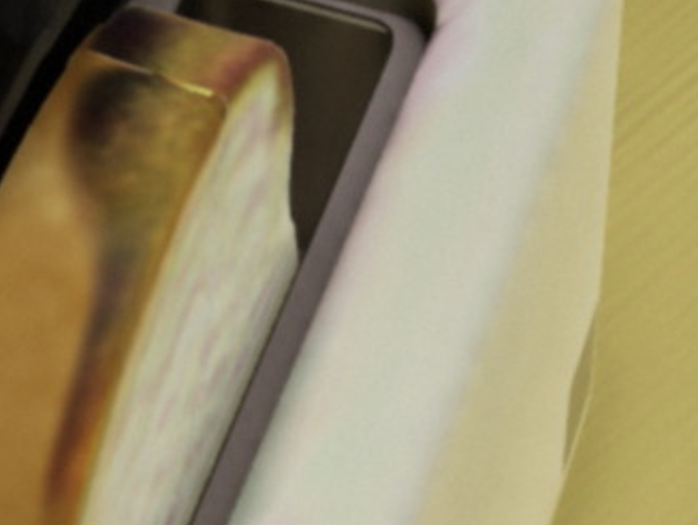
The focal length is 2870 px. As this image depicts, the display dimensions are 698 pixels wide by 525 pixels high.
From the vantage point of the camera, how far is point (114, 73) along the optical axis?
1.135ft

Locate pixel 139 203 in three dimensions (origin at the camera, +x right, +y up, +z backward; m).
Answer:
(-0.024, 0.007, -0.333)

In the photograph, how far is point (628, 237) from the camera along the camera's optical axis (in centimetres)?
58.3

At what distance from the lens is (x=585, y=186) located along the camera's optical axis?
45.3 centimetres

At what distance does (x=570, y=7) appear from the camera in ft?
1.356

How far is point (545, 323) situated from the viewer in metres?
0.447

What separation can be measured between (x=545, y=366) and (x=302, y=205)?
48 mm

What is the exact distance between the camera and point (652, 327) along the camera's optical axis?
571 millimetres

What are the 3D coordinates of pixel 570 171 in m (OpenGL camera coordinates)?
(0.033, 0.014, -0.430)

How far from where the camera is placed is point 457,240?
15.39 inches

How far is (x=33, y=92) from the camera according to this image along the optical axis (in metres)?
0.359

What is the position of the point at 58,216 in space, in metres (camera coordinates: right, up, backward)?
(-0.033, 0.005, -0.330)

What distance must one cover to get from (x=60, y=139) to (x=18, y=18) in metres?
0.035

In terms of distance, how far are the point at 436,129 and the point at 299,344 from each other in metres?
0.036

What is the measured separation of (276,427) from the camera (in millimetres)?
375
